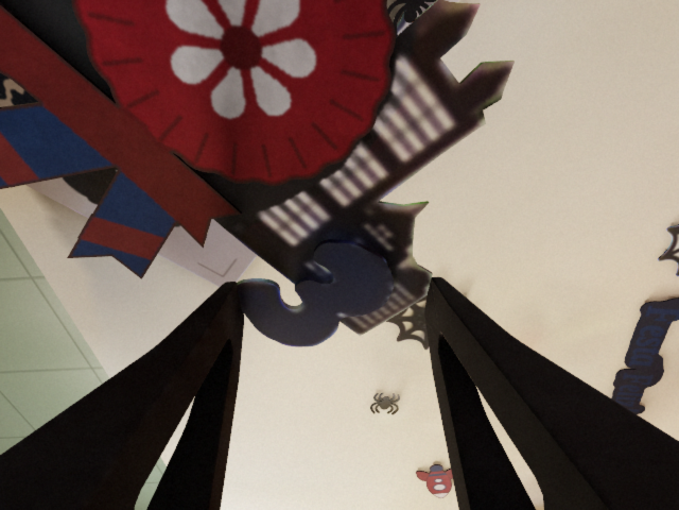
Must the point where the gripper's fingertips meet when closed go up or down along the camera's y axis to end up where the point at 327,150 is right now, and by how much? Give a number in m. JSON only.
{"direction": "up", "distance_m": 0.033}

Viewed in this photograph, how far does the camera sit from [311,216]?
0.318 ft

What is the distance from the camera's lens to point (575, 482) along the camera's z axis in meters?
0.049

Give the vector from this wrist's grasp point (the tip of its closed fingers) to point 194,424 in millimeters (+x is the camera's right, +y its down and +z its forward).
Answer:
(-31, 27, -19)

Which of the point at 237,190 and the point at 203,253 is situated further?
the point at 203,253

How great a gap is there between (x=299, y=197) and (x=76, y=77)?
47 mm

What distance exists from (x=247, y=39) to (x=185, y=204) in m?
0.038

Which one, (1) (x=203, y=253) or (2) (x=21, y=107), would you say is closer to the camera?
(2) (x=21, y=107)

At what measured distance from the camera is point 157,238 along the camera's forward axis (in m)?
0.099

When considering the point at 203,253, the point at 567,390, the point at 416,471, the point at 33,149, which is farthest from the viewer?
the point at 416,471

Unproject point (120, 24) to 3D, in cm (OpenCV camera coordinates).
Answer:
(-3.7, -3.9, 7.1)

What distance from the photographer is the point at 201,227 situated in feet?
0.319

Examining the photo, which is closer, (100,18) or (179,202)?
(100,18)

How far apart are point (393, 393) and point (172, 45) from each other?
13.56 inches

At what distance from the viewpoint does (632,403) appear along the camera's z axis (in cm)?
37.2

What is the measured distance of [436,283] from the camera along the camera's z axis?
0.104 m

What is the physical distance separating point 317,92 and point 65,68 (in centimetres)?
4.6

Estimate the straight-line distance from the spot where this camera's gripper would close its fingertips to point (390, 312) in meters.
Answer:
0.017

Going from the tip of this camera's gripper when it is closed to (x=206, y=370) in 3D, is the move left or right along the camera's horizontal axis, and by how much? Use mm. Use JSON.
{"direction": "left", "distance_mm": 25}

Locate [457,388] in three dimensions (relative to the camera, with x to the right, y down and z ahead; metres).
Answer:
(0.028, 0.031, 0.098)

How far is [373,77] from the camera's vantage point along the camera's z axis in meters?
0.077

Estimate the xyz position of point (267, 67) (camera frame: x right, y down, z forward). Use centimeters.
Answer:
(-1.3, -3.4, 7.6)

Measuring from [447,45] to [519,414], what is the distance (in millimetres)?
64

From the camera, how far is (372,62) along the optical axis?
75mm

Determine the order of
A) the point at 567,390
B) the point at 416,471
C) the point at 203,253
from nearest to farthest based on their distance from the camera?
1. the point at 567,390
2. the point at 203,253
3. the point at 416,471

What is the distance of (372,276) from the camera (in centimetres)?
10.6
